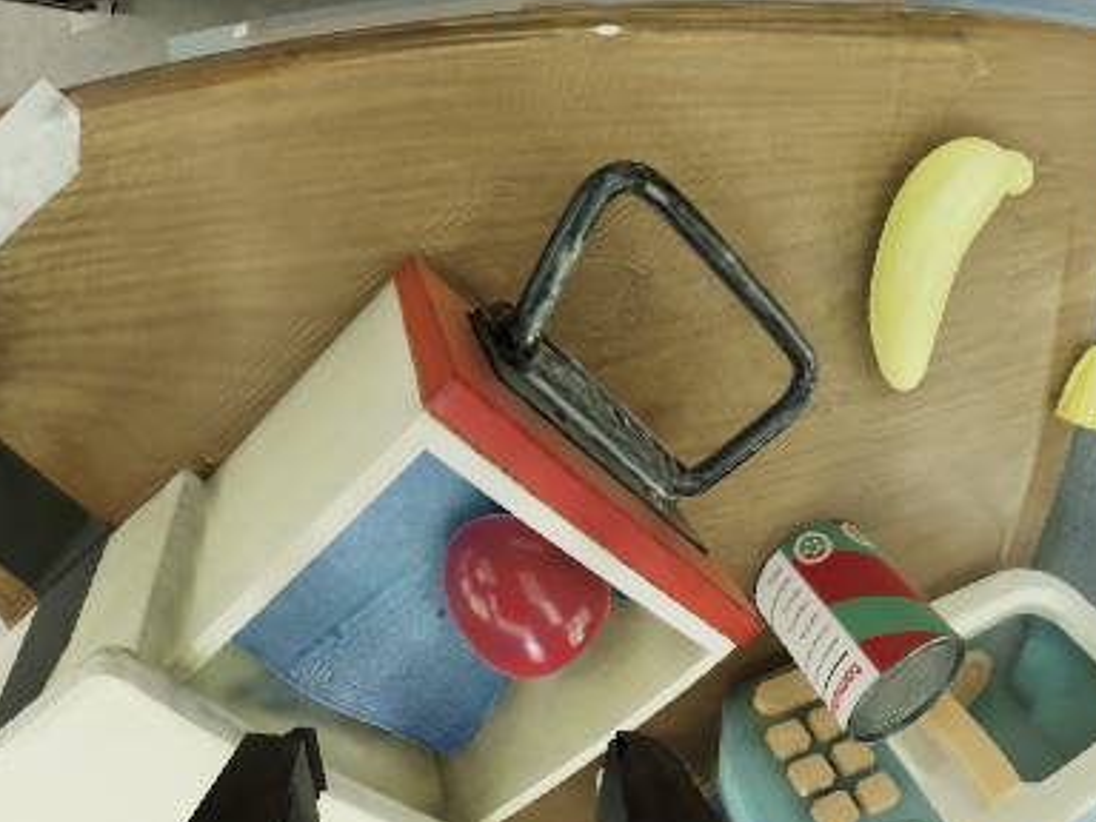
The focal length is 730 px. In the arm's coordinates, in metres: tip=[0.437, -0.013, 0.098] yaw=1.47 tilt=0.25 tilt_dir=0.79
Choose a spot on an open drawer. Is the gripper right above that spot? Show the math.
Open drawer: at (472, 406)
Where the gripper would land: (410, 516)
Offset right in the image ≈ 0.010 m
Offset up in the image ≈ 0.055 m
Image right, in the arm's axes = (cos(yaw), sin(yaw)) = (cos(1.47), sin(1.47)) = (0.101, 0.995)
Image up, in the arm's axes = (-sin(yaw), cos(yaw)) = (-0.995, 0.101)
Move = offset right × image right + offset up × image up = 0.010 × (0.101, 0.995) + 0.055 × (-0.995, 0.101) = (-0.054, 0.016) m
Goal = tip + move = (0.437, -0.013) + (-0.054, 0.016) = (0.383, 0.003) m
Distance to move = √((-0.054)² + 0.016²) = 0.056 m
Lined up (within 0.02 m)? 0.056 ≥ 0.02, so no
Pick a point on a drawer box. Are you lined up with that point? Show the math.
Drawer box: at (81, 680)
Where the gripper would land: (410, 516)
Offset right in the image ≈ -0.075 m
Offset up in the image ≈ 0.004 m
Image right, in the arm's axes = (cos(yaw), sin(yaw)) = (cos(1.47), sin(1.47)) = (0.101, 0.995)
Image up, in the arm's axes = (-sin(yaw), cos(yaw)) = (-0.995, 0.101)
Move = offset right × image right + offset up × image up = -0.075 × (0.101, 0.995) + 0.004 × (-0.995, 0.101) = (-0.012, -0.074) m
Goal = tip + move = (0.437, -0.013) + (-0.012, -0.074) = (0.425, -0.087) m
Distance to move = √((-0.012)² + (-0.074)²) = 0.075 m
Lined up (within 0.02 m)? 0.075 ≥ 0.02, so no
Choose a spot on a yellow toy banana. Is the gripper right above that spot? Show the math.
Yellow toy banana: at (937, 221)
Where the gripper would land: (410, 516)
Offset right in the image ≈ 0.176 m
Offset up in the image ≈ 0.073 m
Image right, in the arm's axes = (cos(yaw), sin(yaw)) = (cos(1.47), sin(1.47)) = (0.101, 0.995)
Image up, in the arm's axes = (-sin(yaw), cos(yaw)) = (-0.995, 0.101)
Move = offset right × image right + offset up × image up = 0.176 × (0.101, 0.995) + 0.073 × (-0.995, 0.101) = (-0.055, 0.182) m
Goal = tip + move = (0.437, -0.013) + (-0.055, 0.182) = (0.382, 0.169) m
Distance to move = √((-0.055)² + 0.182²) = 0.190 m
Lined up (within 0.02 m)? 0.190 ≥ 0.02, so no
